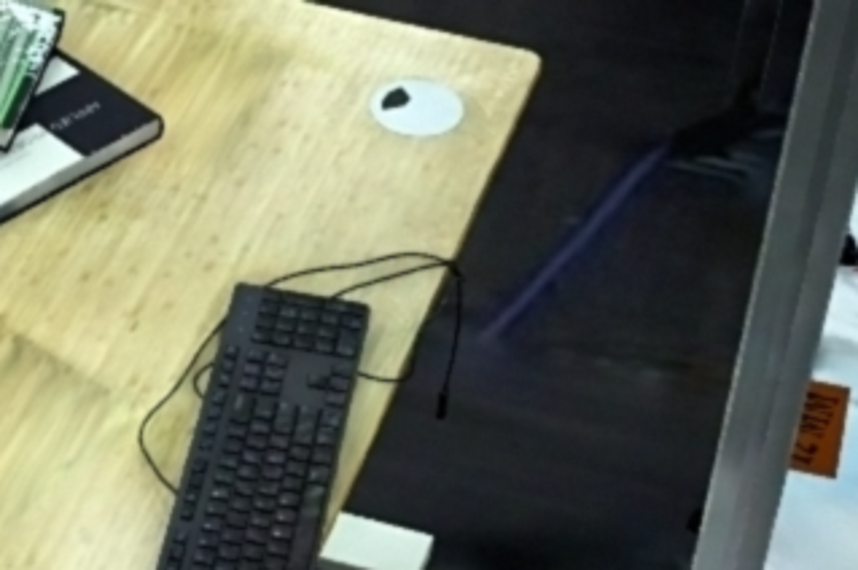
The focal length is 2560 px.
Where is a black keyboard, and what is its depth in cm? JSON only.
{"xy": [297, 367], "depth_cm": 223.8}
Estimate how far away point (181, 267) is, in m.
2.359
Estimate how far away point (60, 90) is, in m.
2.510
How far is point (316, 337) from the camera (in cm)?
226.8
